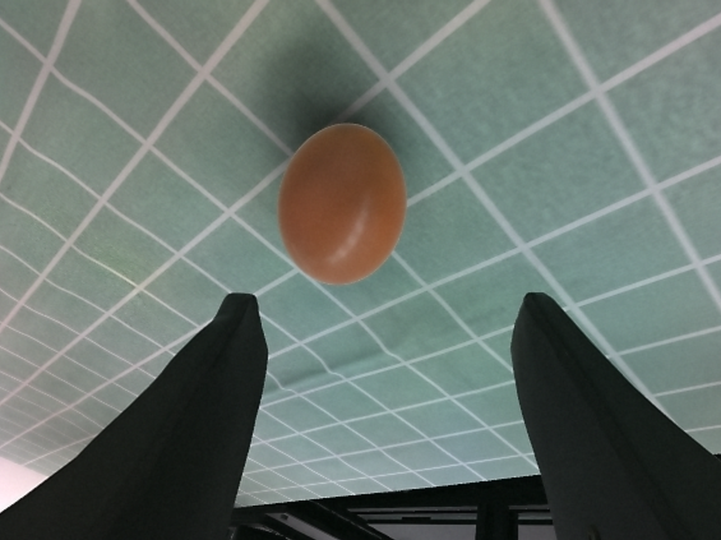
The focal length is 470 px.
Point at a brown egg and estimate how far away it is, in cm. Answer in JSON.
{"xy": [341, 195], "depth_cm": 13.2}
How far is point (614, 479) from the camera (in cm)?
6.4
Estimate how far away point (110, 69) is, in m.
0.161
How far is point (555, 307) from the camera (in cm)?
9.2
